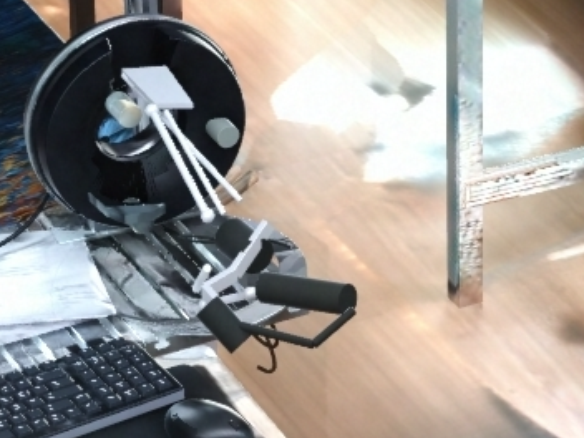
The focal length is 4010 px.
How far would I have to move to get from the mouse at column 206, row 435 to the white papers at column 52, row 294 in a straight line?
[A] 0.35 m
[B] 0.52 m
A
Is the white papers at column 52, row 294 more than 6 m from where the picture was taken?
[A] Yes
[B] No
B
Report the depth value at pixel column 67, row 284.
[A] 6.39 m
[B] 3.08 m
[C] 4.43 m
C
